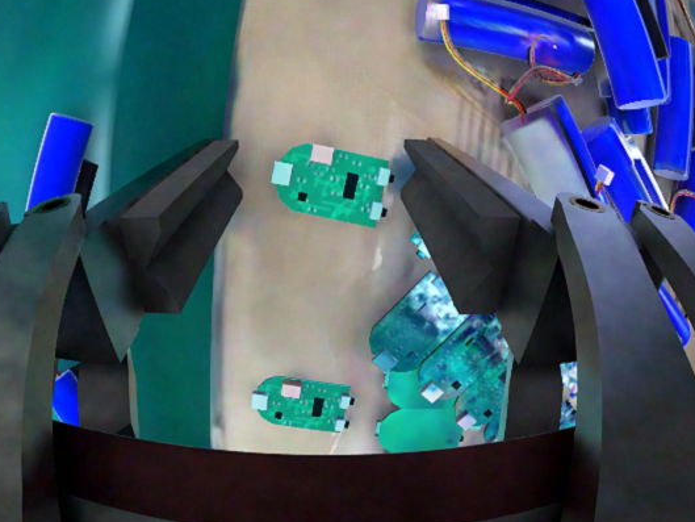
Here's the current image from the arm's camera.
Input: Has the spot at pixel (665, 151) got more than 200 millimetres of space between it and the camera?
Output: nope
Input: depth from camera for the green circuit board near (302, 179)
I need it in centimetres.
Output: about 12.6 centimetres
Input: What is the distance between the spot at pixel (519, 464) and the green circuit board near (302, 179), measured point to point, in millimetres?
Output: about 117 millimetres
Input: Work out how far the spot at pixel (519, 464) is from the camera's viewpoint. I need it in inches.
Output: about 0.7 inches
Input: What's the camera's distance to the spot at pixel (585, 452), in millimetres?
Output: about 16 millimetres
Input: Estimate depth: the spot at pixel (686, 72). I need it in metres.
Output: about 0.105 metres
